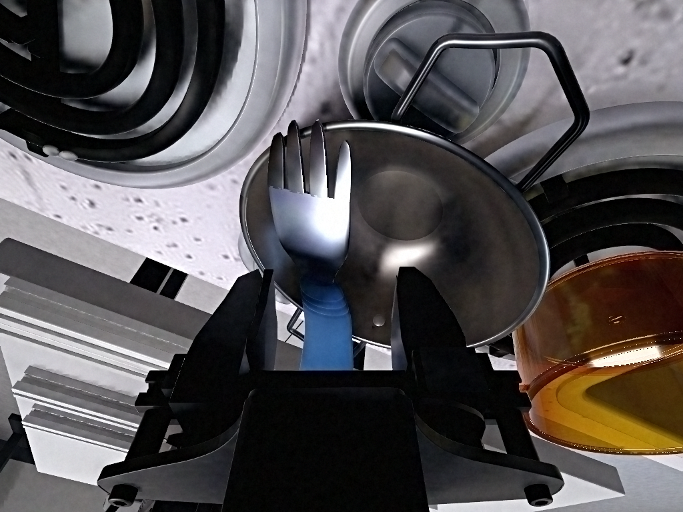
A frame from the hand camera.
1. Who's farther from the camera here, pixel column 469, row 61 or pixel column 379, row 178?
pixel column 379, row 178
2. Pixel column 491, row 349 and pixel column 507, row 380: which of them is farther from the lens?
pixel column 491, row 349
3. depth from camera for the fork at column 327, row 223
Answer in inches.
4.2
4. How far is pixel column 469, row 61 located from the fork at column 327, row 223 in inches?
2.3
5. Say how much deeper pixel column 311, row 324 sits than pixel column 651, row 9. Answer in inches.
1.9
